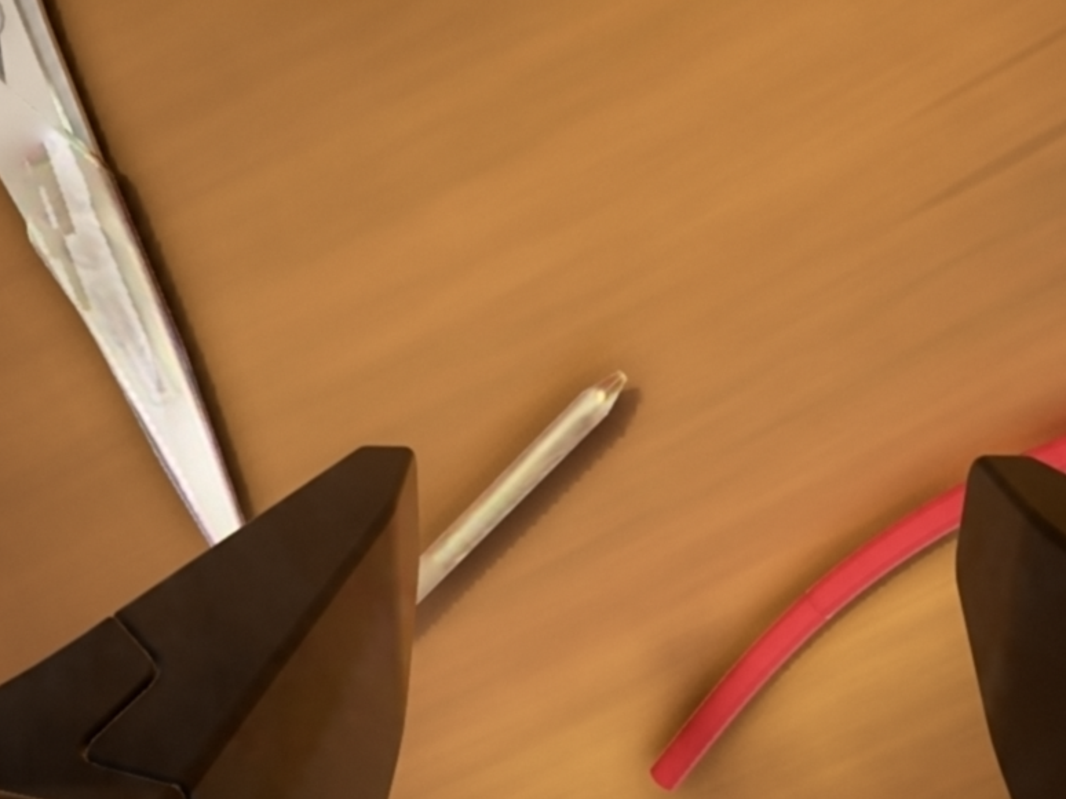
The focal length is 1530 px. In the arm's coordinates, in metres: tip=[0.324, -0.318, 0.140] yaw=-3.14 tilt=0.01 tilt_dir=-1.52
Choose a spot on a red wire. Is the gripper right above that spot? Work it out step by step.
Red wire: at (862, 562)
Going straight down, the gripper lands at: (643, 214)
Offset right in the picture ≈ 0.029 m
Offset up in the picture ≈ -0.043 m
Picture right, in the arm's axes = (cos(yaw), sin(yaw)) = (cos(-3.14), sin(-3.14)) = (-1.000, -0.002)
Picture up, in the arm's axes = (-sin(yaw), cos(yaw)) = (0.002, -1.000)
Move = offset right * picture right + offset up * picture up = 0.029 * (-1.000, -0.002) + (-0.043) * (0.002, -1.000) = (-0.029, 0.043) m
Goal = tip + move = (0.324, -0.318) + (-0.029, 0.043) = (0.295, -0.275) m
Length of the move = sqrt((-0.029)^2 + 0.043^2) = 0.052 m
Lined up (within 0.02 m)? 0.052 >= 0.02, so no
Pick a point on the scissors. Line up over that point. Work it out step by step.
Scissors: at (40, 164)
Going straight down, the gripper lands at: (643, 214)
Offset right in the picture ≈ -0.069 m
Offset up in the picture ≈ 0.007 m
Picture right, in the arm's axes = (cos(yaw), sin(yaw)) = (cos(-3.14), sin(-3.14)) = (-1.000, -0.002)
Picture up, in the arm's axes = (-sin(yaw), cos(yaw)) = (0.002, -1.000)
Move = offset right * picture right + offset up * picture up = -0.069 * (-1.000, -0.002) + 0.007 * (0.002, -1.000) = (0.069, -0.007) m
Goal = tip + move = (0.324, -0.318) + (0.069, -0.007) = (0.393, -0.325) m
Length of the move = sqrt(0.069^2 + (-0.007)^2) = 0.069 m
Already lined up (within 0.02 m)? 0.069 >= 0.02, so no
